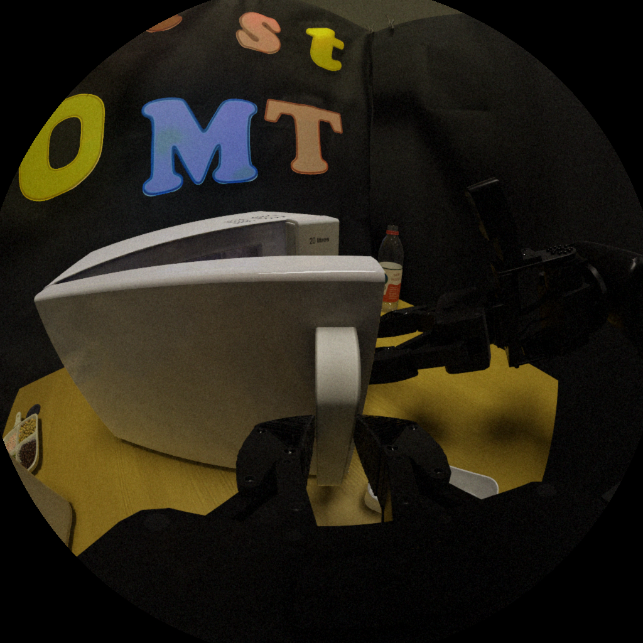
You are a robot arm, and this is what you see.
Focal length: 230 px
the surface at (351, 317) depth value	12.5 centimeters
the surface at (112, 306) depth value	11.8 centimeters
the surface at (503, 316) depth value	15.9 centimeters
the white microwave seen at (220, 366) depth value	14.3 centimeters
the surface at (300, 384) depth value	15.0 centimeters
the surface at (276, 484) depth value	6.5 centimeters
